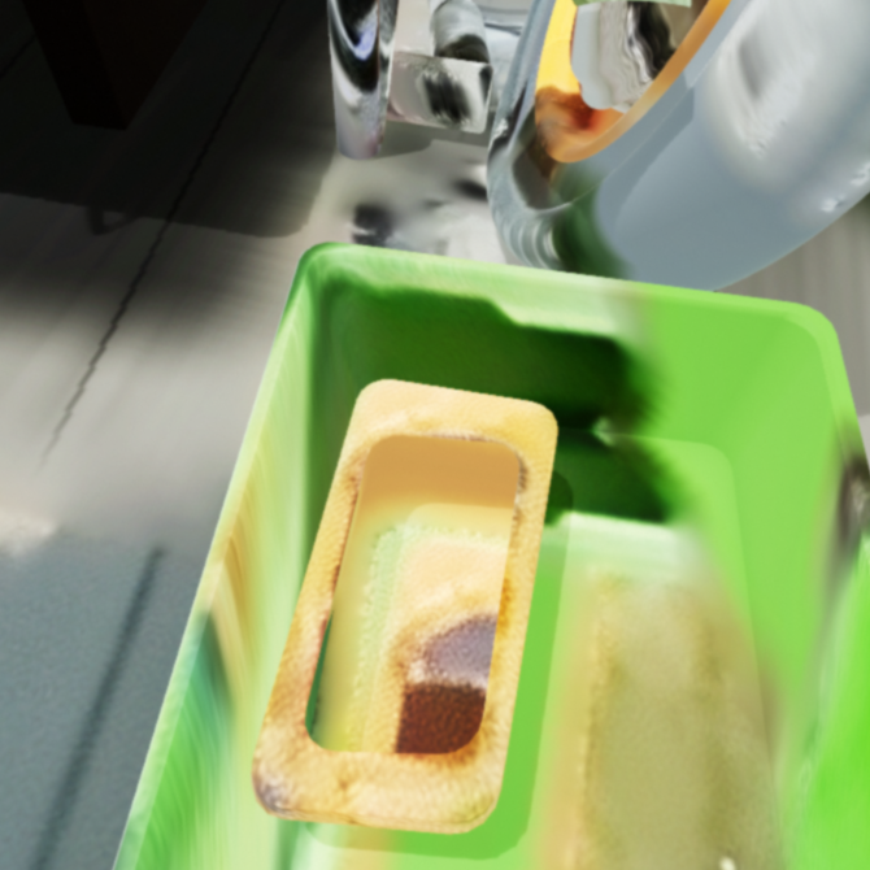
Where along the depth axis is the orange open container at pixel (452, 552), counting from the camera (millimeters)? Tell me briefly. Estimated at 377 millimeters.
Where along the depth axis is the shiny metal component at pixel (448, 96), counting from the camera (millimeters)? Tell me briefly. Estimated at 546 millimeters.
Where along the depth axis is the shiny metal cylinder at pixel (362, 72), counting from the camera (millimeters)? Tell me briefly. Estimated at 501 millimeters.
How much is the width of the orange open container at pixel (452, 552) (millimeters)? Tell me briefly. Close to 93 millimeters.
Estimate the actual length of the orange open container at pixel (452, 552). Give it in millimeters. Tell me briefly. 190 millimeters.
